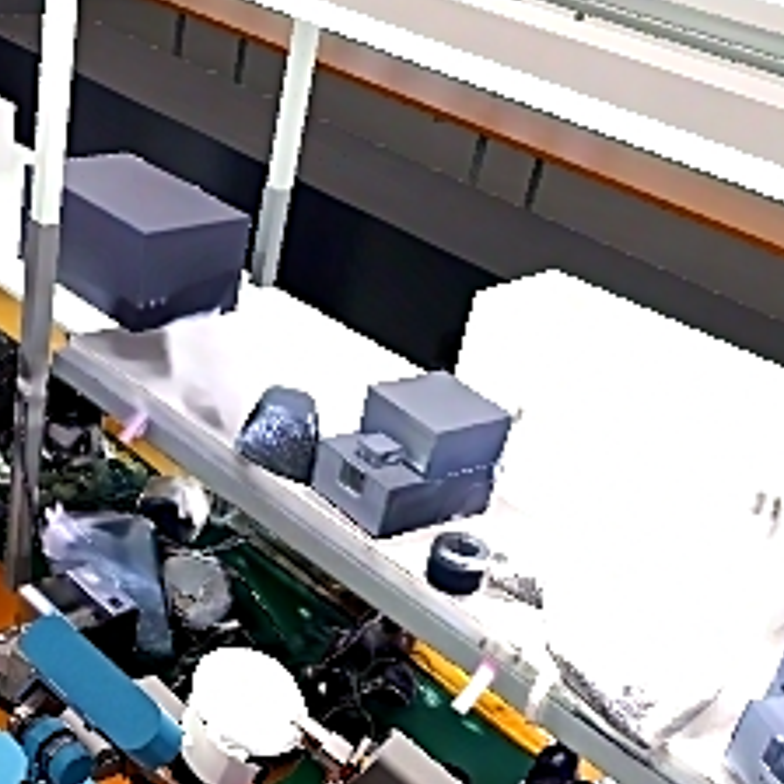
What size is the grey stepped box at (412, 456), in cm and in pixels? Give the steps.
True size ≈ 18.6 cm
Edges: (360, 421), (488, 507)
Size in the image = √((488 − 360)² + (507 − 421)²) = 154 px
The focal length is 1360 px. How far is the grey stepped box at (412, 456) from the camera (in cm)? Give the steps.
Distance = focal length × true size ÷ size in the image = 1360 × 18.6 ÷ 154 = 164.3 cm
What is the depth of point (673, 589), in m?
1.548
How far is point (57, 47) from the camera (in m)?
1.685
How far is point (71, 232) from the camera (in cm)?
199.5
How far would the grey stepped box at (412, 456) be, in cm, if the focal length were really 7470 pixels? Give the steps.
Distance = focal length × true size ÷ size in the image = 7470 × 18.6 ÷ 154 = 902.2 cm
